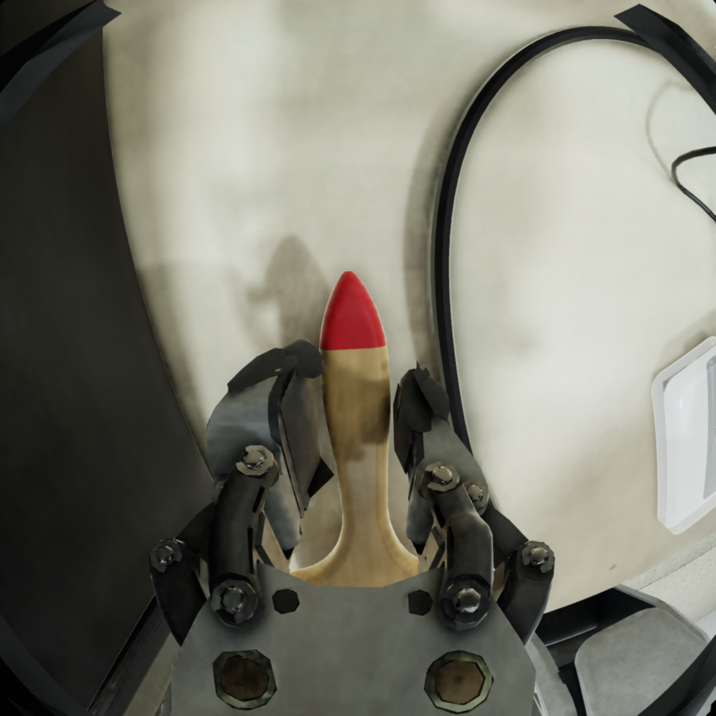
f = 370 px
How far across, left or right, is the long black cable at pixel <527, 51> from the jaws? 7.0 cm to the right
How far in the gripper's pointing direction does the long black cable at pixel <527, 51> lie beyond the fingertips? 6.3 cm
